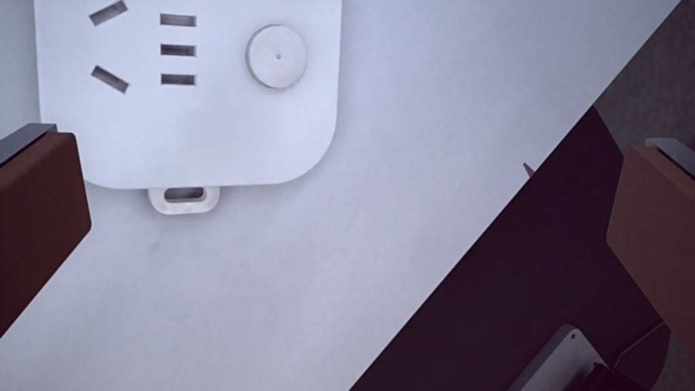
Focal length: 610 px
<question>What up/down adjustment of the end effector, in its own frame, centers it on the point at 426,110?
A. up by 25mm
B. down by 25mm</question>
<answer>B</answer>
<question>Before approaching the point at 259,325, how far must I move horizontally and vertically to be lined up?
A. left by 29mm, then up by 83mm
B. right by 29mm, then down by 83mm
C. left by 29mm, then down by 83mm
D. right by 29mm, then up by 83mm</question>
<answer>C</answer>
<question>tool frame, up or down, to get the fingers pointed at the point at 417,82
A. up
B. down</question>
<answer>B</answer>
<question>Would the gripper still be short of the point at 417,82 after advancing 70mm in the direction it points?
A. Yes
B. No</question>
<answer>A</answer>
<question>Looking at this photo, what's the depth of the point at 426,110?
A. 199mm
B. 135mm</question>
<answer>A</answer>
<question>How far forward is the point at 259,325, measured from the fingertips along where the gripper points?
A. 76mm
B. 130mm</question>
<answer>A</answer>
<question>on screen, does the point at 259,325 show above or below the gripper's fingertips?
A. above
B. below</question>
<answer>B</answer>
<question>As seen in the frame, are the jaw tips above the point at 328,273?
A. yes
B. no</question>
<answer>A</answer>
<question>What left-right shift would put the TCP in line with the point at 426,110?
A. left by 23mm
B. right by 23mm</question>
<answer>B</answer>
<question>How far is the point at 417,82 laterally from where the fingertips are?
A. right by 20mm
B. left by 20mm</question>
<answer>A</answer>
